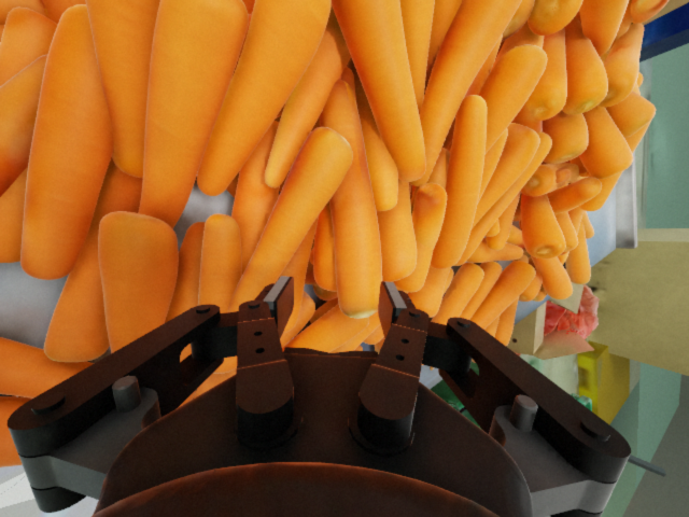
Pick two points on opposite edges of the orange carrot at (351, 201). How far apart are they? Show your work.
Real span ≈ 19.2 cm
Edge pixels: (339, 78), (363, 317)
Span in pixels = √((363 − 339)² + (317 − 78)²) = 240 px
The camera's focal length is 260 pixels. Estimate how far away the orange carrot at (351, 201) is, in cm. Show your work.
Distance = focal length × real span ÷ span in pixels = 260 × 19.2 ÷ 240 = 20.8 cm
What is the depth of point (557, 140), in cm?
33.9
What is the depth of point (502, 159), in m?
0.313
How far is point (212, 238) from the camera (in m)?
0.200
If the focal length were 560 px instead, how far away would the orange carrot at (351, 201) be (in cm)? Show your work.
Distance = focal length × real span ÷ span in pixels = 560 × 19.2 ÷ 240 = 44.8 cm
